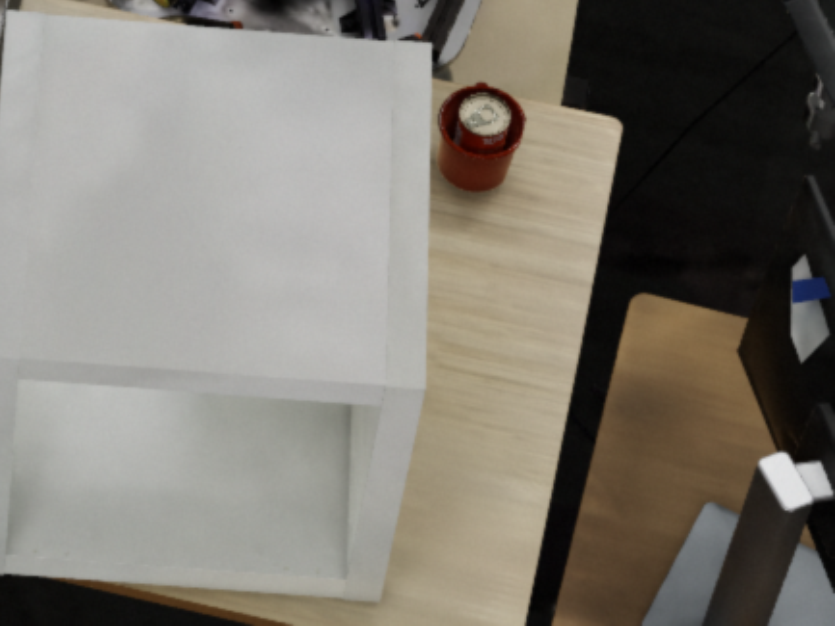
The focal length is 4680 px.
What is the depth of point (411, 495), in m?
4.697
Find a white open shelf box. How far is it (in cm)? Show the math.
Pixel: (189, 355)
Edge pixels: (186, 587), (227, 29)
Apparent size = sqrt((227 - 186)^2 + (587 - 29)^2) = 560 px
True size ≈ 55.7 cm
Depth = focal length * true size / apparent size = 4680 * 55.7 / 560 = 465.5 cm
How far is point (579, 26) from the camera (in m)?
6.290
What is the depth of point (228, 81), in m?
4.447
